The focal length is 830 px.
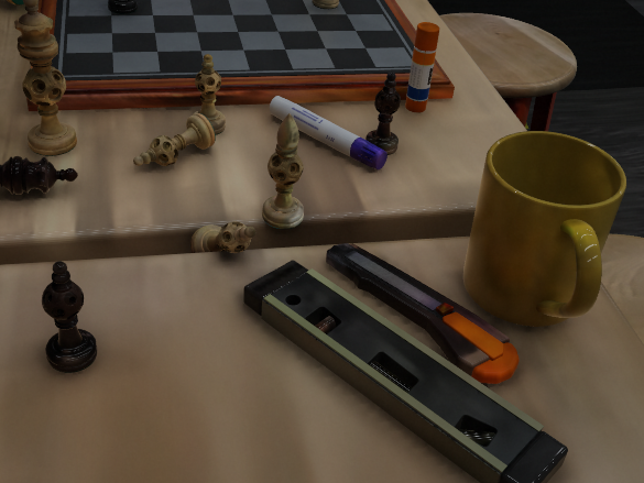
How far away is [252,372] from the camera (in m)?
0.492

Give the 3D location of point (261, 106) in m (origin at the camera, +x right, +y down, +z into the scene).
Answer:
(-0.054, -0.121, 0.738)

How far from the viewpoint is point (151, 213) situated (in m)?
0.604

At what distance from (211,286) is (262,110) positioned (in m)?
0.236

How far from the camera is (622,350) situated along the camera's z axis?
529 mm

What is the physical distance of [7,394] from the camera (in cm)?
46.7

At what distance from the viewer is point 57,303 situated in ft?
1.487

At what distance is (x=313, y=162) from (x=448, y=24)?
1110mm

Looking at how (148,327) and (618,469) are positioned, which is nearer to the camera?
(618,469)

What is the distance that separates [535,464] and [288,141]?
0.261 metres

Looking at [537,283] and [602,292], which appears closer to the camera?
[537,283]

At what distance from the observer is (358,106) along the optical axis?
75.2 centimetres

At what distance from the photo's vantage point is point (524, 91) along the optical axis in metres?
1.498

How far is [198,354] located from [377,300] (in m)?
0.123

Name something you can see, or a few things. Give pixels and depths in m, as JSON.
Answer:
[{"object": "yellow mug", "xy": [531, 213], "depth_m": 0.481}]

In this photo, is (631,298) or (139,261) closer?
(139,261)

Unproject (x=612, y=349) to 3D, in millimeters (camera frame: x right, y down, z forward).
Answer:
(187, 70, 529)

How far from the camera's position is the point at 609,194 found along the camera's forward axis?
518mm
